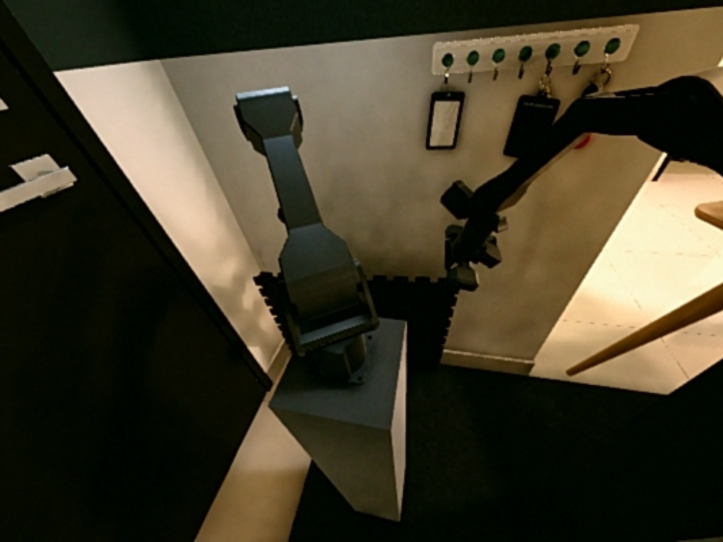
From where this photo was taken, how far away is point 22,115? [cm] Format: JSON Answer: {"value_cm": 44.1}
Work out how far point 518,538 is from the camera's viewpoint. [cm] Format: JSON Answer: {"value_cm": 74.4}
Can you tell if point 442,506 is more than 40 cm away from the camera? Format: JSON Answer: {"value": true}
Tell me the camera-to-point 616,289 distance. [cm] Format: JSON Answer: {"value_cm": 135.0}
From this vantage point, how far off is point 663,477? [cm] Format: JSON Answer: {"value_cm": 34.3}
